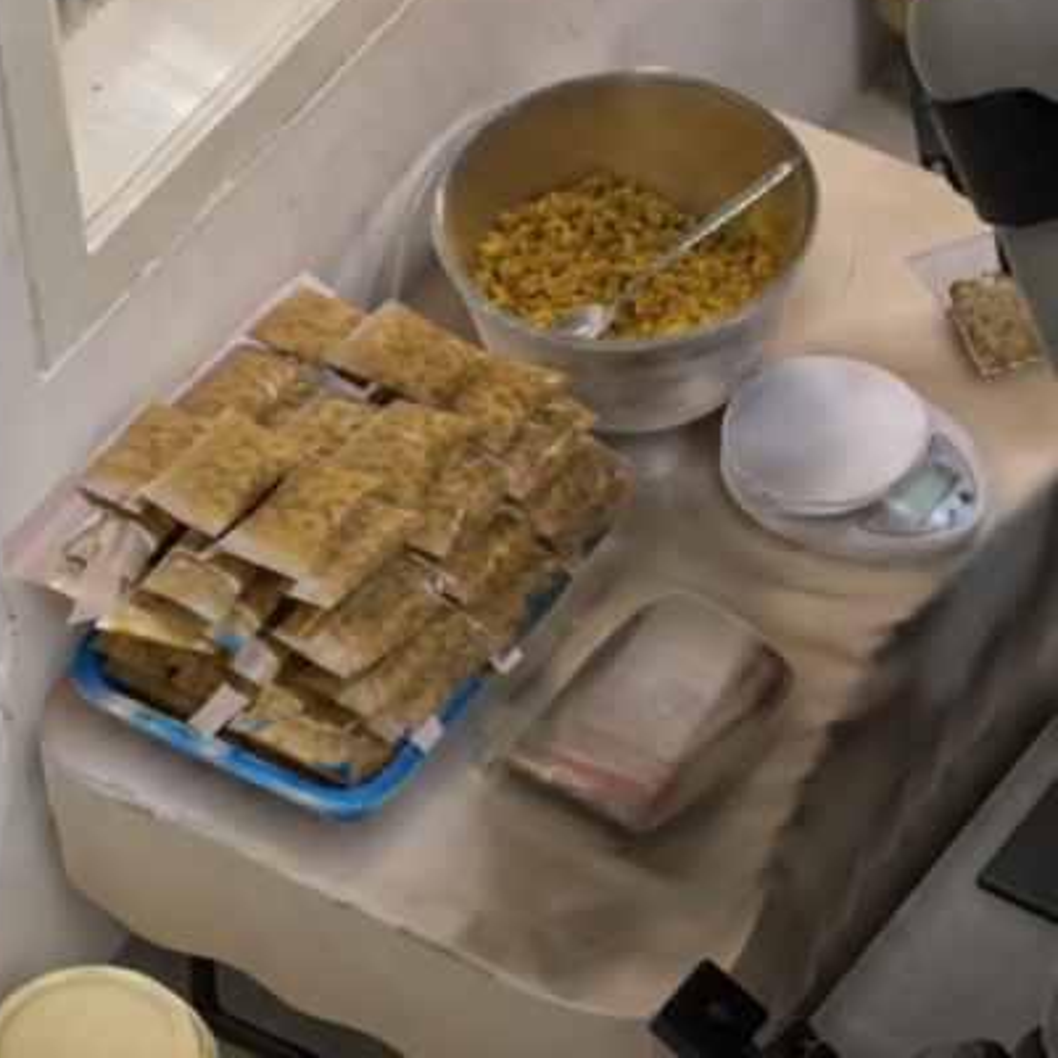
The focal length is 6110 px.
The white digital kitchen scale width?
Close to 0.16 metres.
Camera-to-blue tray range?
3.19 metres from the camera.
